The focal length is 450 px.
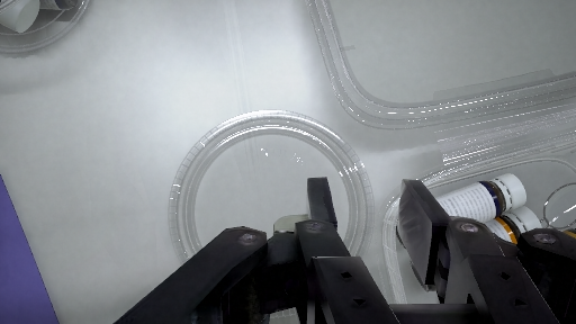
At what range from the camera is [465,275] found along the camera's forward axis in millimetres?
104

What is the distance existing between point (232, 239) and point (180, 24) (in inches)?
7.84

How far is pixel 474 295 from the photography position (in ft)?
0.32

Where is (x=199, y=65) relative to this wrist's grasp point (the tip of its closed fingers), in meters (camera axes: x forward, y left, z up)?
(0.109, 0.081, 0.075)

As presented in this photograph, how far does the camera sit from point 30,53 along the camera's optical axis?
27.2cm

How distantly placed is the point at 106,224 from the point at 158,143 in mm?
58

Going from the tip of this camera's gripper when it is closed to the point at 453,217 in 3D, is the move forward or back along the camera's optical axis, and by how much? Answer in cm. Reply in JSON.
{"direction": "back", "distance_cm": 2.7}

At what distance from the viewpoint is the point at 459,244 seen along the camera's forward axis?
0.380ft

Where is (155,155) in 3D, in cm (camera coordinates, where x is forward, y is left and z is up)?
(27.7, 8.1, 0.4)

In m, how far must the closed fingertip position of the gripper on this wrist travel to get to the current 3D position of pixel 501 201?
0.14

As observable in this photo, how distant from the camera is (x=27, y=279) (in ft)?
0.88

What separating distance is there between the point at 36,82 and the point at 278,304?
0.748 feet

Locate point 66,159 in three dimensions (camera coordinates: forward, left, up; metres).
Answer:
(0.273, 0.133, 0.002)

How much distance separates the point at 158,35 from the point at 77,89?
2.31 inches

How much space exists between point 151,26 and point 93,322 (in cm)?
18.3

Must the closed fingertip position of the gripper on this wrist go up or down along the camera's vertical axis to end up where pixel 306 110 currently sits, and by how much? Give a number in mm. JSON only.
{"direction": "up", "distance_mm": 47}

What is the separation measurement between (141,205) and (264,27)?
0.13 m

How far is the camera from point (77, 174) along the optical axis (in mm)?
273

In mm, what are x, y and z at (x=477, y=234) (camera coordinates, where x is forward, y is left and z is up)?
(122, -51, -20)

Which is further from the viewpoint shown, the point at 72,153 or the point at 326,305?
the point at 72,153

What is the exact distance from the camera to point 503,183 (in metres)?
0.27

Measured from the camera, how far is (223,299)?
0.12 meters

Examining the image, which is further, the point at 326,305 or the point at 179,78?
the point at 179,78

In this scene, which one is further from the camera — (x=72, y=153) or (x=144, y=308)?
(x=72, y=153)

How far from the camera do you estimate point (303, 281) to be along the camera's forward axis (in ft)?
0.40
